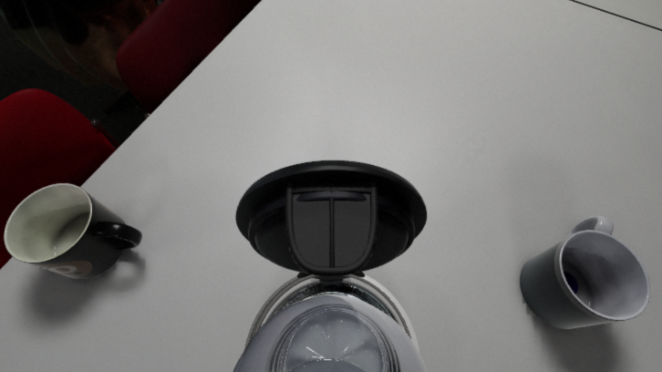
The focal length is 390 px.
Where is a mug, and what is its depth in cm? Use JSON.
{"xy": [599, 282], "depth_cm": 45.6}
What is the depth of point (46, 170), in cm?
63.6
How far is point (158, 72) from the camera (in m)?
0.68
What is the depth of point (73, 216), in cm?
49.8
